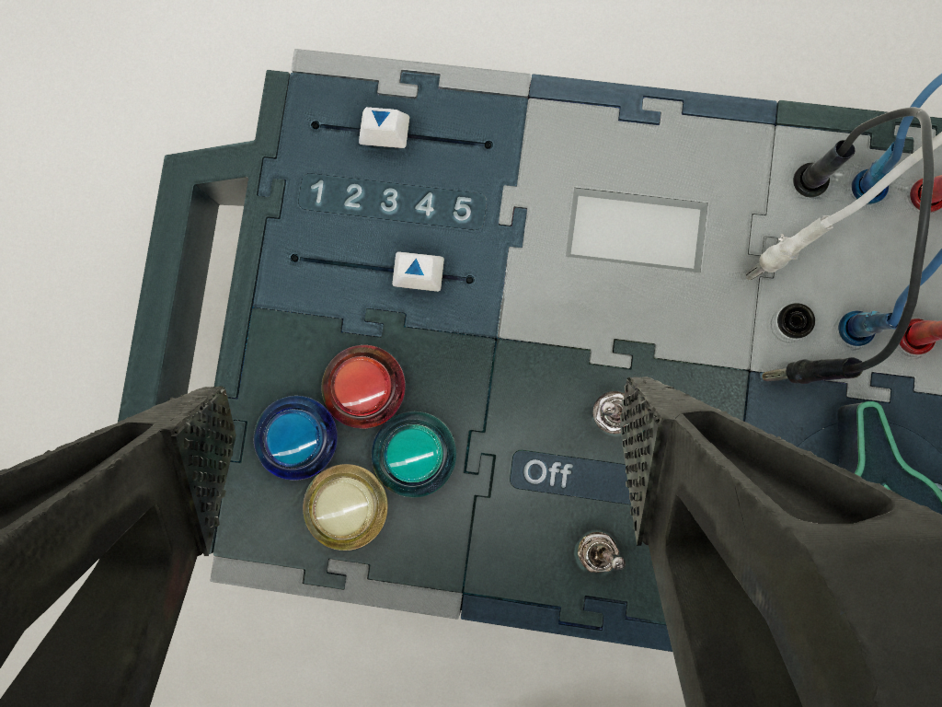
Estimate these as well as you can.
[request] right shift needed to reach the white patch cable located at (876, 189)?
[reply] yep
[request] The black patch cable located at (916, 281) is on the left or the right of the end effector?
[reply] From what I can see, right.
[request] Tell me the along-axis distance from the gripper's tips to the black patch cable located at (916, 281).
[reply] Looks like 9.0 centimetres.
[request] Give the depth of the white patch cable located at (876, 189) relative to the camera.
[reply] 25.5 centimetres or so.
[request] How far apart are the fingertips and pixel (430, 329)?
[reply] About 18.1 centimetres straight-line.
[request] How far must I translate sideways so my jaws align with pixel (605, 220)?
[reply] Looks like 6.2 centimetres to the right.
